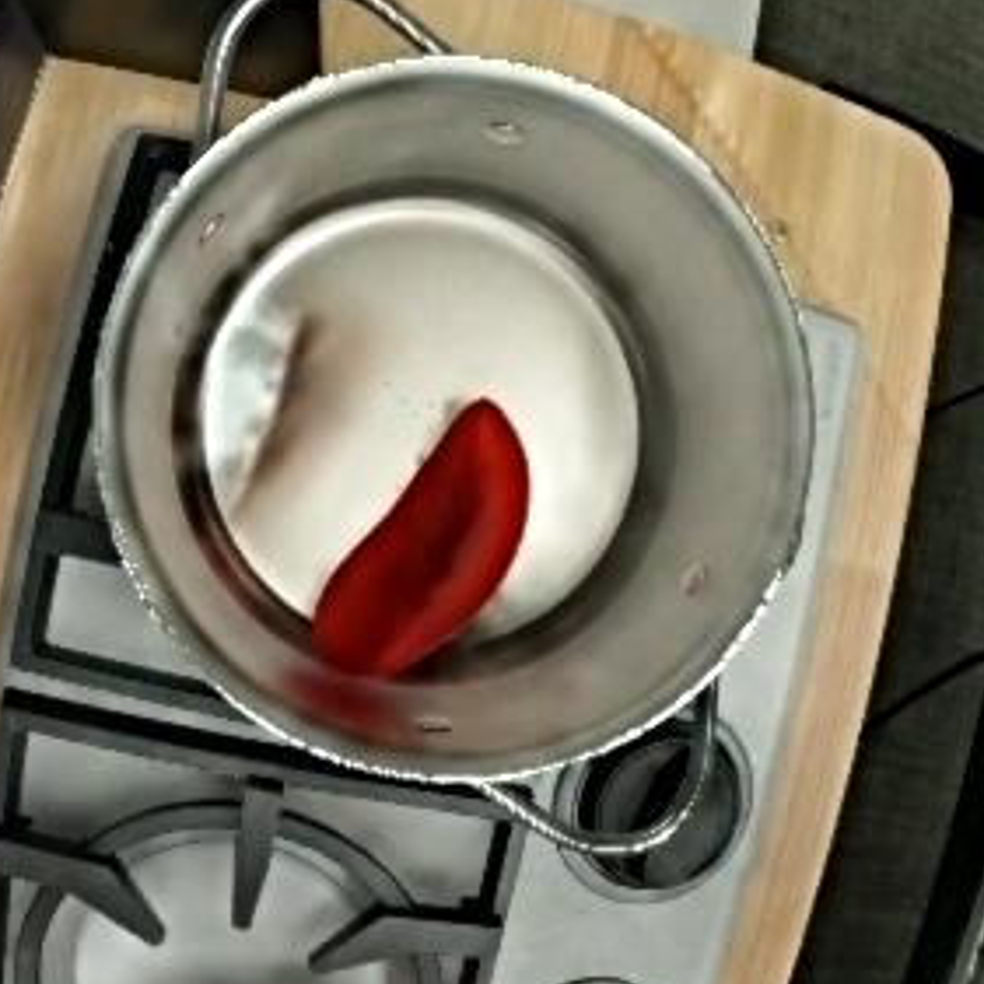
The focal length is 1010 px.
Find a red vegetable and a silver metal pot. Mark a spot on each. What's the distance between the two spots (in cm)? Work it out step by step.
Red vegetable: pixel (456, 544), depth ≈ 21.0 cm
Silver metal pot: pixel (625, 414), depth ≈ 23.5 cm
Gap across the image ≈ 4.9 cm
Depth gap = 23.5 - 21.0 = 2.5 cm
Distance = √(gap across the image² + depth gap²) = √(4.9² + 2.5²) = 5.5 cm
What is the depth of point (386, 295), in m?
0.224
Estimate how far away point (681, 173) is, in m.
0.177
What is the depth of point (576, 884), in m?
0.261
